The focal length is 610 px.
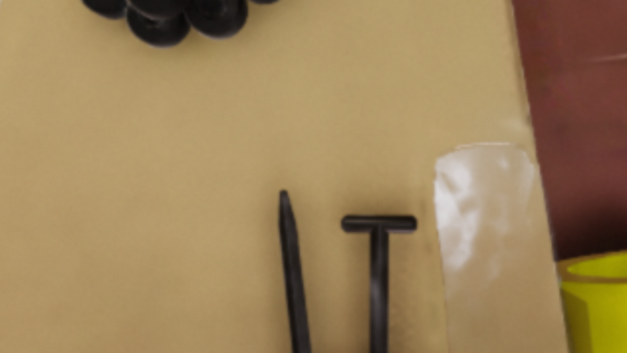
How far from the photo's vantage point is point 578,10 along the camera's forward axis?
1.044 metres

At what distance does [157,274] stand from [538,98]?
996mm

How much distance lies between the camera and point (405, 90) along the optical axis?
6.26 inches

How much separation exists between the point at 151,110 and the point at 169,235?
0.033 meters

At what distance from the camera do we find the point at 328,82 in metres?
0.163

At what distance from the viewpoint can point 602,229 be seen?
1017 millimetres

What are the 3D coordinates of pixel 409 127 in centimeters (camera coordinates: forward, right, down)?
(15.8, 2.5, -1.3)

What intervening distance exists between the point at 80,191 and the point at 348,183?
7.1 cm

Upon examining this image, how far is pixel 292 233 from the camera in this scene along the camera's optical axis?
0.158 m

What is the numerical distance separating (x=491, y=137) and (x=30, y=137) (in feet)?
0.401

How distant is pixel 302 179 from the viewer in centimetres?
16.3

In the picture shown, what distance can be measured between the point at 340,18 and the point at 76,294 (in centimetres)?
10.1

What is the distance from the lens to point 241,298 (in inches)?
6.47

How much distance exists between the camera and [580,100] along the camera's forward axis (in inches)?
40.76

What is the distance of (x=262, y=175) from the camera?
0.165m

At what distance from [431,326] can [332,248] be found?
0.033 m

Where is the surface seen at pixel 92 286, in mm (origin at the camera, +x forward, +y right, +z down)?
(172, -57, 29)

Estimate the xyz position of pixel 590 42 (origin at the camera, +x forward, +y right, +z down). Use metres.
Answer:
(1.038, 0.490, -0.238)
